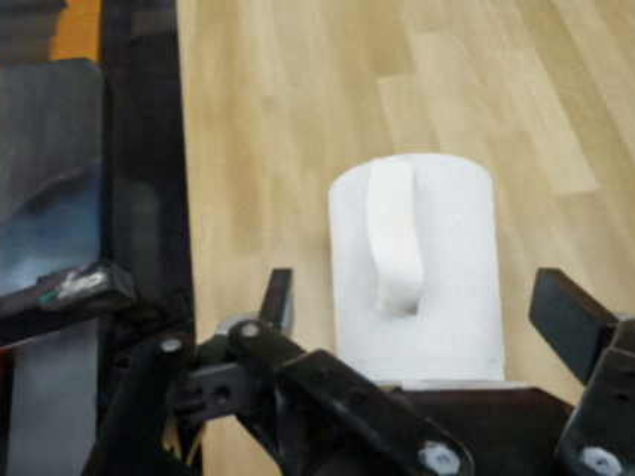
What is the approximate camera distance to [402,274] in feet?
0.45

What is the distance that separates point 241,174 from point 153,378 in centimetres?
16.8

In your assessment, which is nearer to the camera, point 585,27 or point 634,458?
point 634,458

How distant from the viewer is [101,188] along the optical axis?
24.4cm

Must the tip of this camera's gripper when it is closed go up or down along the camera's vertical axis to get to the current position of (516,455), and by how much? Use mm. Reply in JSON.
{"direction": "down", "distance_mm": 24}

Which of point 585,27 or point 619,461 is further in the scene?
point 585,27

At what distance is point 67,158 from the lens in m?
0.25

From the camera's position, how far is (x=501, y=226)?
9.31 inches

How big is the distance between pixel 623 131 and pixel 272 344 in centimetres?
26.1

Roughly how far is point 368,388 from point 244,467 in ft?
0.45

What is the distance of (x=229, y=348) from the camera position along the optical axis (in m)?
0.11

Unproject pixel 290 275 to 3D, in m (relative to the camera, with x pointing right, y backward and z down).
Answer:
(-0.009, -0.147, 0.013)

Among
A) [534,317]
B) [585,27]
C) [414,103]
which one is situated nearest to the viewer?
[534,317]

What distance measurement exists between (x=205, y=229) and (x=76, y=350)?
8.4 centimetres

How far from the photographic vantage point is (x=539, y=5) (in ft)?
0.98

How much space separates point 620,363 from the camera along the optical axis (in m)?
0.09

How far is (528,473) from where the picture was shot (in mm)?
74

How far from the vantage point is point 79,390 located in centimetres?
20.3

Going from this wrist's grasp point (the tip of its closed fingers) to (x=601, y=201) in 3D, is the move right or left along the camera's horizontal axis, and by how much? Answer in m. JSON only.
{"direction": "right", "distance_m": 0.123}

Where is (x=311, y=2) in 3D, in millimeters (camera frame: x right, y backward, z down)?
(-4, -300, -161)

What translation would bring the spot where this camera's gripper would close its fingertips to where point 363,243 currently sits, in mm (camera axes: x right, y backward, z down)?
(-17, 2, -13)

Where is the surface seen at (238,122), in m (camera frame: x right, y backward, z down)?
(-0.047, -0.263, -0.069)

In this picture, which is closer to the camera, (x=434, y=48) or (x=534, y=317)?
(x=534, y=317)

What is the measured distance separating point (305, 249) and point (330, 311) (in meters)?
0.04

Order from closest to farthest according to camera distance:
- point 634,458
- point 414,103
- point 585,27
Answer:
point 634,458 < point 414,103 < point 585,27

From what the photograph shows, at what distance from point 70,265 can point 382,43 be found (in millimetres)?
227

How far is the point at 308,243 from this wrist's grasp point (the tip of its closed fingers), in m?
0.08
